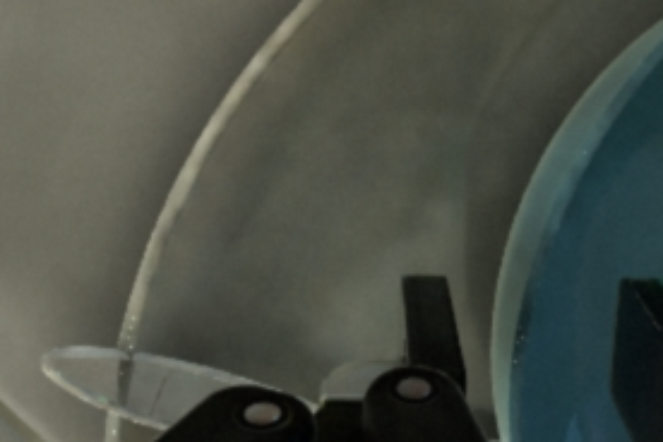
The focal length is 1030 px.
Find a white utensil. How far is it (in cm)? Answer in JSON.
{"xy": [150, 402], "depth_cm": 16.7}
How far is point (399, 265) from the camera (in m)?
0.214
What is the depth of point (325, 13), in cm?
16.8
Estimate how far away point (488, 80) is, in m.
0.211
